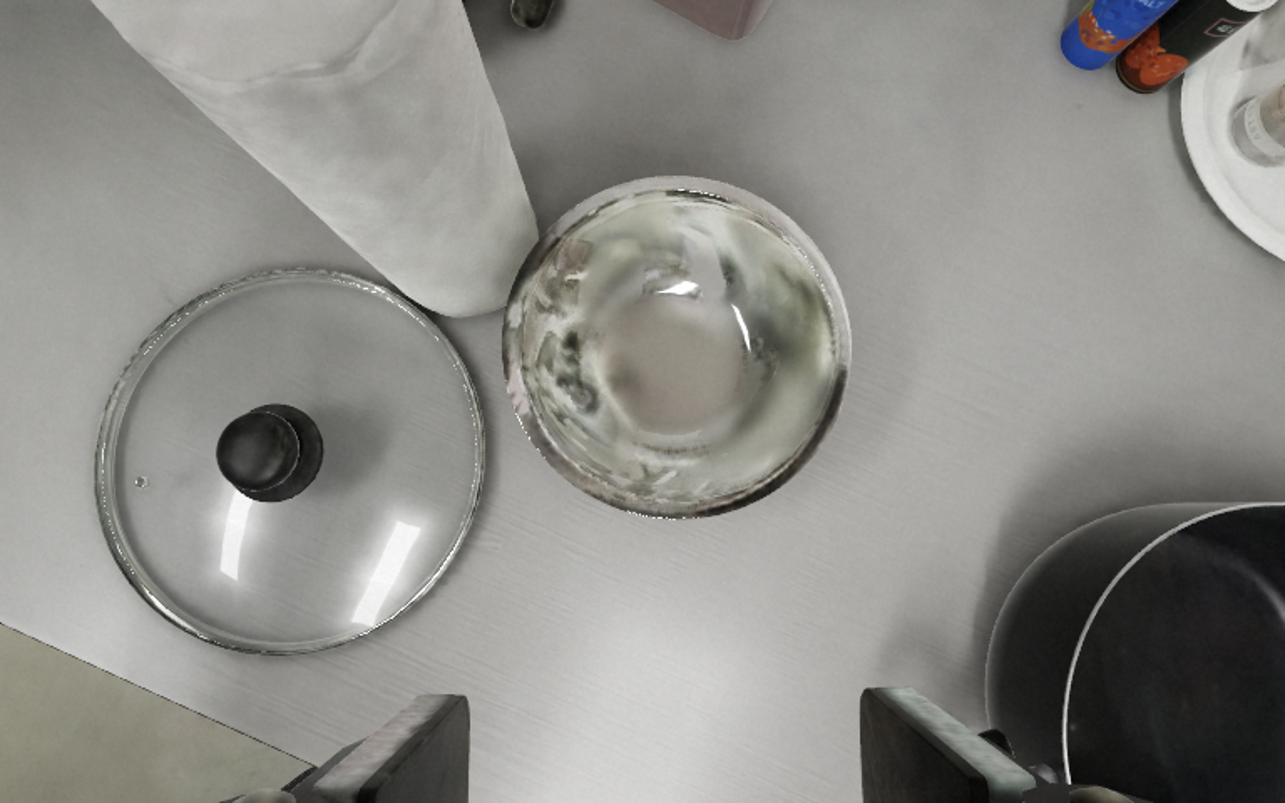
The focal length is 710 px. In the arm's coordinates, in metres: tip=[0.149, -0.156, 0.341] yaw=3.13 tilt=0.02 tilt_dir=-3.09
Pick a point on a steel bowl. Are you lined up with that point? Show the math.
Steel bowl: pixel (711, 407)
Spot straight below the gripper: (634, 554)
Gap right in the picture ≈ 0.052 m
Gap up in the picture ≈ 0.097 m
Picture right, in the arm's axes = (cos(yaw), sin(yaw)) = (cos(3.13), sin(3.13)) = (-1.000, 0.012)
Picture up, in the arm's axes = (-sin(yaw), cos(yaw)) = (-0.012, -1.000)
Move = gap right · picture right + gap up · picture up = 0.052 · (-1.000, 0.012) + 0.097 · (-0.012, -1.000) = (-0.053, -0.096) m
Target = tip + move = (0.149, -0.156) + (-0.053, -0.096) = (0.096, -0.252) m
Length of the move = √((-0.053)² + (-0.096)²) = 0.110 m
Lined up (within 0.02 m)? 0.110 ≥ 0.02, so no
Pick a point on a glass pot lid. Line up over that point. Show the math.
Glass pot lid: pixel (358, 472)
Spot straight below the gripper: (634, 554)
Gap right in the picture ≈ -0.169 m
Gap up in the picture ≈ 0.052 m
Picture right, in the arm's axes = (cos(yaw), sin(yaw)) = (cos(3.13), sin(3.13)) = (-1.000, 0.012)
Picture up, in the arm's axes = (-sin(yaw), cos(yaw)) = (-0.012, -1.000)
Move = gap right · picture right + gap up · picture up = -0.169 · (-1.000, 0.012) + 0.052 · (-0.012, -1.000) = (0.168, -0.054) m
Target = tip + move = (0.149, -0.156) + (0.168, -0.054) = (0.317, -0.210) m
Length of the move = √(0.168² + (-0.054)²) = 0.176 m
Lined up to begin with (within 0.02 m)? 0.176 ≥ 0.02, so no
